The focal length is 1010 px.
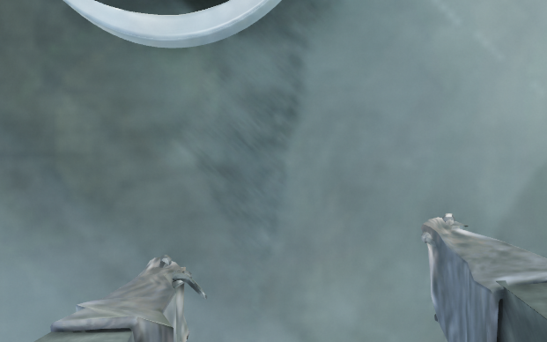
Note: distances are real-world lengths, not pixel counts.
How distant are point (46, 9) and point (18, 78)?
0.055 ft

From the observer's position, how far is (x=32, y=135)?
0.232 m

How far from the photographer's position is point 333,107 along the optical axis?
0.227 metres

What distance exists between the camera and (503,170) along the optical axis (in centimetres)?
22.3

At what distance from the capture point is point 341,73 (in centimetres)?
22.7

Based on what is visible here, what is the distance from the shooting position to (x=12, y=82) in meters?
0.234

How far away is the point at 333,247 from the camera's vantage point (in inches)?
8.84

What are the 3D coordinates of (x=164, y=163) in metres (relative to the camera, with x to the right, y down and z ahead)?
(-0.025, -0.002, 0.229)

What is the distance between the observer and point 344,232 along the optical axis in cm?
22.5

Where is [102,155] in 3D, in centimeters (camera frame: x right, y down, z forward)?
(-3.9, -0.3, 23.1)

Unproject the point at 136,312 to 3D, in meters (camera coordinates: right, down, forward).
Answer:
(-0.017, 0.018, 0.129)

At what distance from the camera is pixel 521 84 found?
0.734 ft

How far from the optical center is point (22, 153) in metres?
0.232

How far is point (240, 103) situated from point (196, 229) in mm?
30

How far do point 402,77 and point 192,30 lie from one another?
0.210 feet
